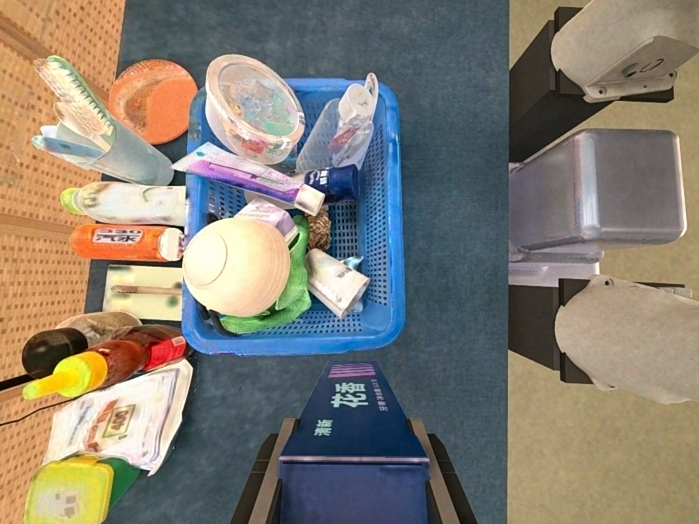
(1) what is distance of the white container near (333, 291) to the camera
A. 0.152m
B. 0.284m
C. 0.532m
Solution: B. 0.284m
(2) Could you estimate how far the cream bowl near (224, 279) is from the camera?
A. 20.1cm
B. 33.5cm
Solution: A. 20.1cm
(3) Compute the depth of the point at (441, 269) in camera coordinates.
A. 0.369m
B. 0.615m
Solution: A. 0.369m
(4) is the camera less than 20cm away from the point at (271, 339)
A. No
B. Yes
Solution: A. No
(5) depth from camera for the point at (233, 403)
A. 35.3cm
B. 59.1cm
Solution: A. 35.3cm
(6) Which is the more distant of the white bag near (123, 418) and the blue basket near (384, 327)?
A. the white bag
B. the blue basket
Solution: A. the white bag
